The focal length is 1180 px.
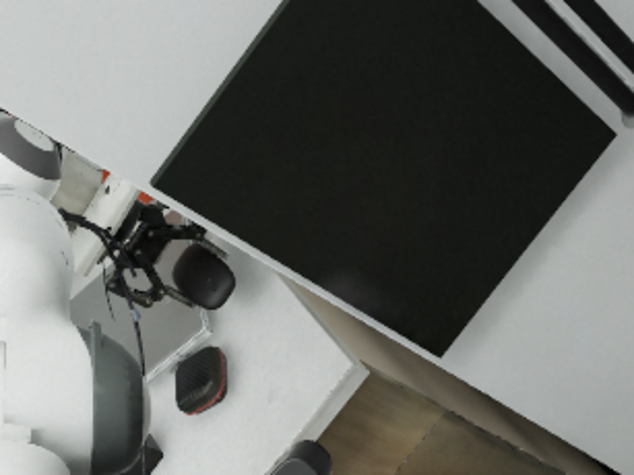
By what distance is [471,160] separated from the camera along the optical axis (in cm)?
99.9

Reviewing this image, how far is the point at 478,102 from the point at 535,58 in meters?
0.061

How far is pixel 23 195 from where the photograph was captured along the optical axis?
3.262 feet

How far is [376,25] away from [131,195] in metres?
0.458

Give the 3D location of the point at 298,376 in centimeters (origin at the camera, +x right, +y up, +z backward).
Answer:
(-2.1, -15.6, -131.7)

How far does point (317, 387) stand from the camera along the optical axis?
4.231 ft

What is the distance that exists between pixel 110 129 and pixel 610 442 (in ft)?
2.296

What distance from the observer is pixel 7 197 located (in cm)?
97.7

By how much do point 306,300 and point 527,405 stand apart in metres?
0.327

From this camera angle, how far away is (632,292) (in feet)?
3.863

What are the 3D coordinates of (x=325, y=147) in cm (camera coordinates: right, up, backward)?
(0.7, 7.0, -92.7)

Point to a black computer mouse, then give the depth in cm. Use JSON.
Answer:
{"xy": [213, 273], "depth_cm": 139.4}

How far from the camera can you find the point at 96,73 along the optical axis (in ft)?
2.712

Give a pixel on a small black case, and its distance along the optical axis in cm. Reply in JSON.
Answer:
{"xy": [209, 370], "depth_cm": 137.9}

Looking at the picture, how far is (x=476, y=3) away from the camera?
92.9 centimetres

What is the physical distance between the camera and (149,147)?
0.870 m
